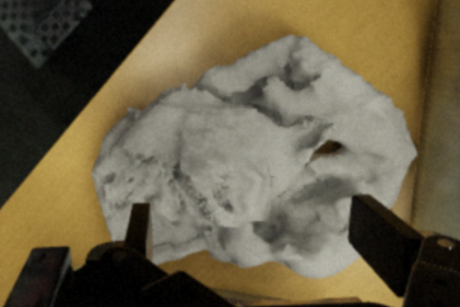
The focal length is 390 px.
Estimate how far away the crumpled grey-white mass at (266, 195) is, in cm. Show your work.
Real size ≈ 15.3 cm
Opposite edges: (211, 67), (300, 275)
Size in pixels = √((300 - 211)² + (275 - 67)²) = 226 px
Distance from the camera = focal length × real size / size in pixels = 390 × 15.3 / 226 = 26.4 cm
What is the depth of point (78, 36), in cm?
98.2
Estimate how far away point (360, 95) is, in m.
0.246
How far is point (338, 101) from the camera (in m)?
0.250
